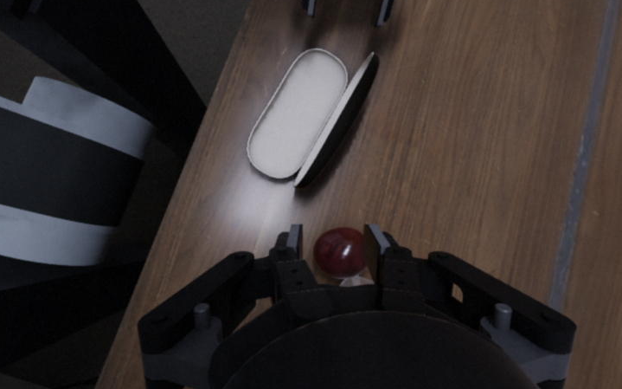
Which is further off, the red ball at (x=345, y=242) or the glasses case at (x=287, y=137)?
the glasses case
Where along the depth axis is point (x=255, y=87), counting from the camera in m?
0.385 metres
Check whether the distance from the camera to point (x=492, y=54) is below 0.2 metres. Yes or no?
no
